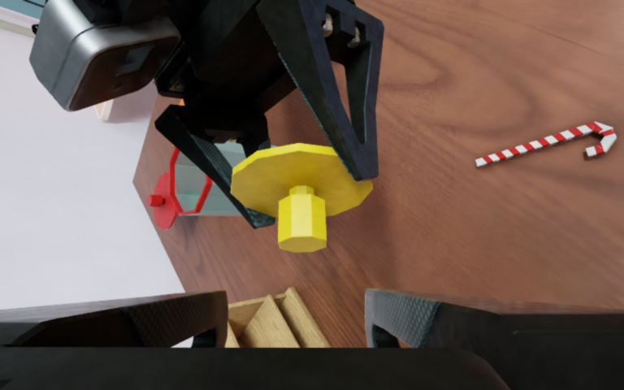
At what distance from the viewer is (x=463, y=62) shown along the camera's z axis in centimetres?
33.8

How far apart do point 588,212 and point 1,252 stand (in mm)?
864

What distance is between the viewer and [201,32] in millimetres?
154

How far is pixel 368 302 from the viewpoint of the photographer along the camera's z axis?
10.6 centimetres

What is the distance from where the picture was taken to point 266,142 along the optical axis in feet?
0.712

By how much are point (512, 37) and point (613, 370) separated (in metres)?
0.350

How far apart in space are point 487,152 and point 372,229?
5.83 inches

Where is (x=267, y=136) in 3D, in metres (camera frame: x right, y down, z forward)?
(-0.029, -0.038, 0.222)

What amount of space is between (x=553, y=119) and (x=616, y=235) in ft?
0.329

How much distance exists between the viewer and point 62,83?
119 millimetres

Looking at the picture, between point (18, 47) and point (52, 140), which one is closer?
point (52, 140)

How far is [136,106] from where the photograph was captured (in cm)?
145.2

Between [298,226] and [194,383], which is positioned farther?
[298,226]

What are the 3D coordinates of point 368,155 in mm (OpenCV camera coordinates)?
(25, -17, 149)

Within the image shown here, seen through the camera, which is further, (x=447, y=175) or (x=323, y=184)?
(x=447, y=175)

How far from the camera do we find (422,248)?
35.7 cm

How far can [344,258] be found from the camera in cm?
42.8

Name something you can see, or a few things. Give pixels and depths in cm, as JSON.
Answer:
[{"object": "candy cane", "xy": [545, 140], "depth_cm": 28.0}, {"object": "yellow lid", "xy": [298, 201], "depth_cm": 15.6}]
